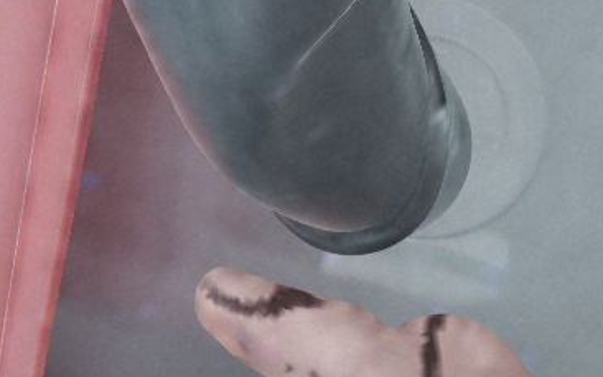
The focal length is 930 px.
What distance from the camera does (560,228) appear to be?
0.23 m

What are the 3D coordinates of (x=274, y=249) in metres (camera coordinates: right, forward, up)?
(-0.007, 0.252, -0.016)

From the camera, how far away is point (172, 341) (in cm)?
24.6

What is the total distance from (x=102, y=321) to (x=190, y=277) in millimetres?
26

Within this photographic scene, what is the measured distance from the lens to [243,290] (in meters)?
0.13

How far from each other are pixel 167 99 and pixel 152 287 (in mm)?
52

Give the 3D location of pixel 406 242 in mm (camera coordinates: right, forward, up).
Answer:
(27, 241, -14)

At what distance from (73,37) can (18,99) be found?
1.12 inches

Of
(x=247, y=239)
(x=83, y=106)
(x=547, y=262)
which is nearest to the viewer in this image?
(x=83, y=106)

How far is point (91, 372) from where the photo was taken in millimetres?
222

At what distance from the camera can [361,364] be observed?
0.13m

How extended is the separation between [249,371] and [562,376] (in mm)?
80

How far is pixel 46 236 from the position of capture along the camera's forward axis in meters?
0.17

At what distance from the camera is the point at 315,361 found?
12.8 cm

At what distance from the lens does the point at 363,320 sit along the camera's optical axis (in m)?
0.13

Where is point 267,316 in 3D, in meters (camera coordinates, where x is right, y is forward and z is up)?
(-0.005, 0.129, -0.018)

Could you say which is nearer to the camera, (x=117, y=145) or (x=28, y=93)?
(x=28, y=93)

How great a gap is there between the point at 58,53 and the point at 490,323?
128 mm

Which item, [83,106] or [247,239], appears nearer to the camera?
[83,106]

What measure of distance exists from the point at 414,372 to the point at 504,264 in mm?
116

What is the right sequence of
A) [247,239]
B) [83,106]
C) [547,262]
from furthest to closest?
[247,239]
[547,262]
[83,106]

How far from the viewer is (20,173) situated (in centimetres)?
19.2

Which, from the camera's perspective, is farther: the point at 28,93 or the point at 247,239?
the point at 247,239
